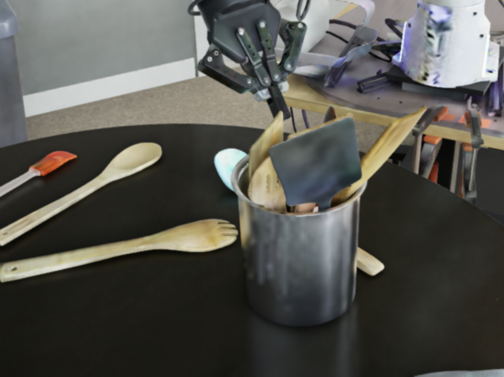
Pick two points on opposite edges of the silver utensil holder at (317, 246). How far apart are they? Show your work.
Actual size ≈ 12.7 cm
Edges: (240, 237), (357, 249)
Size in the image = sqrt((357 - 240)^2 + (249 - 237)^2) = 118 px
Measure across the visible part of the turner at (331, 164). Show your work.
Actual size ≈ 7.6 cm
Edges: (281, 183), (359, 155)
Size in the image = sqrt((359 - 281)^2 + (183 - 155)^2) = 83 px
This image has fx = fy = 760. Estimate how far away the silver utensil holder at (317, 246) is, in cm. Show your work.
Distance from the camera = focal length * actual size / size in the image = 760 * 12.7 / 118 = 81.8 cm
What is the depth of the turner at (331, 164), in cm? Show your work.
Distance from the camera = focal length * actual size / size in the image = 760 * 7.6 / 83 = 69.6 cm
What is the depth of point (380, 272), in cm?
91.4
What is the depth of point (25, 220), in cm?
102.3
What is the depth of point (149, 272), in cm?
93.4
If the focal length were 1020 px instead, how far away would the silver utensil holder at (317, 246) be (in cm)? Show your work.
Distance from the camera = focal length * actual size / size in the image = 1020 * 12.7 / 118 = 109.8 cm
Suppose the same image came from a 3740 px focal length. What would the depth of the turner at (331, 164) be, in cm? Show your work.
Distance from the camera = focal length * actual size / size in the image = 3740 * 7.6 / 83 = 342.5 cm
